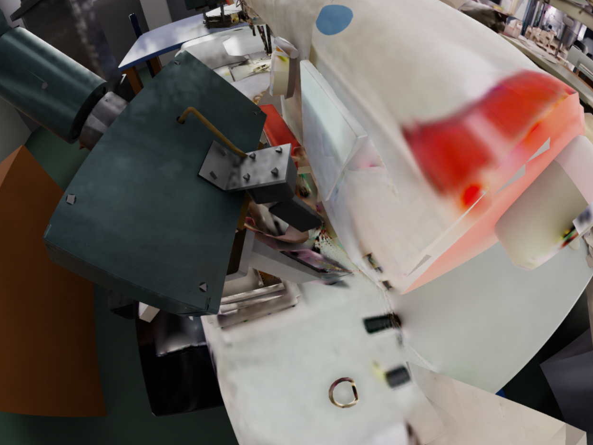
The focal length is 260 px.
How far is pixel (546, 238) away from the metal ring at (355, 391)?
Answer:
About 0.171 metres, straight-line.
How far from the camera would you say the metal ring at (355, 391) is?
Answer:
It's 0.171 metres away.
How much distance separates the camera from pixel (296, 212)?
Answer:
Approximately 0.204 metres.
I want the one farther from the camera, pixel (94, 380) or pixel (546, 238).
Answer:
The more distant is pixel (94, 380).
Can you tell how far pixel (145, 355) is from the camera?
Answer:
Roughly 0.267 metres.
Tell me the distance between the camera and pixel (365, 197).
Answer:
The depth is 0.131 metres.
is pixel (384, 157) nearer to camera compared to pixel (87, 185)
Answer:
no
What is the distance between pixel (384, 157) and pixel (145, 355), measured point to point?
Answer:
~0.347 metres
